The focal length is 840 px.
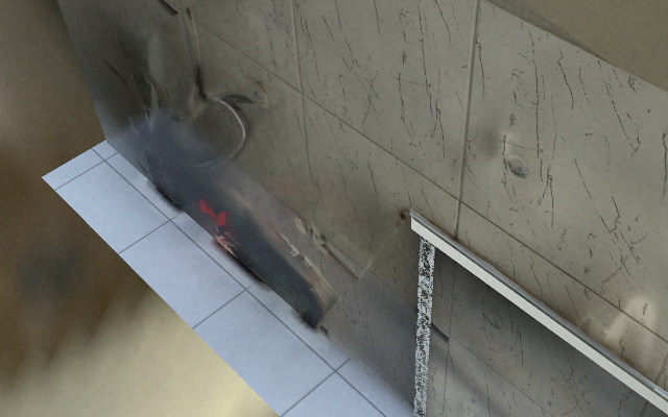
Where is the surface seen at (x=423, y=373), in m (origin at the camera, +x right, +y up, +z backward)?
(0.244, -0.453, -2.305)

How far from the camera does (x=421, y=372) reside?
7.583 ft

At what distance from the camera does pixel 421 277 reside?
201.0cm

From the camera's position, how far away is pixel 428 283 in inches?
78.61

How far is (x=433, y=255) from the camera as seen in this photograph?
75.09 inches

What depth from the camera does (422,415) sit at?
97.34 inches

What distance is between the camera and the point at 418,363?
2.293 m

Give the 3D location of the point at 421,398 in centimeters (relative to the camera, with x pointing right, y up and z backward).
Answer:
(25.0, -54.6, -241.0)

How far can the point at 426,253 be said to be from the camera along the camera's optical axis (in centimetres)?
192.7

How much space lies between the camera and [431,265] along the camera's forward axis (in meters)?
1.938

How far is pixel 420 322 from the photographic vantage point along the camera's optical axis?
84.51 inches
